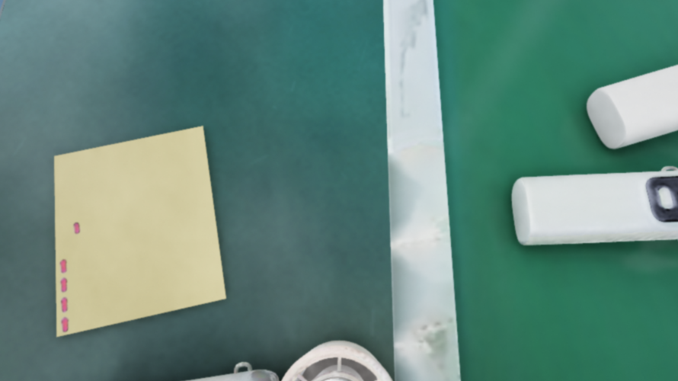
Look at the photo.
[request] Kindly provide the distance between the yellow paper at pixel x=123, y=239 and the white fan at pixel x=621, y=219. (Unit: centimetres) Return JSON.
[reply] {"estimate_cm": 30}
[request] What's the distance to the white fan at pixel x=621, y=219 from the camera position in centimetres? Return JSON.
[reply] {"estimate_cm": 20}
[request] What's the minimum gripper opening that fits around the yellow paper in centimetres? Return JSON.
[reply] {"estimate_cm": 10}
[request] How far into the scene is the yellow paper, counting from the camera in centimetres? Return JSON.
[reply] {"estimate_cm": 22}
